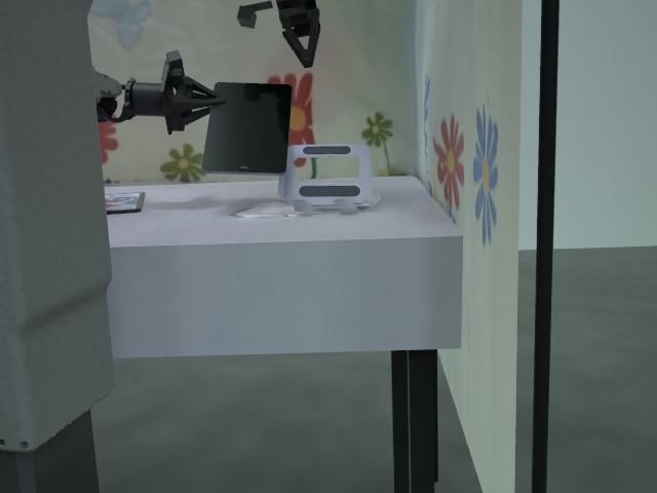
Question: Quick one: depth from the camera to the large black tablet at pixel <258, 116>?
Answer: 1.34 meters

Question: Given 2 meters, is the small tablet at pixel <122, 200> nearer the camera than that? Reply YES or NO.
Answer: YES

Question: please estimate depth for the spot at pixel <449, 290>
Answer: 1.08 meters

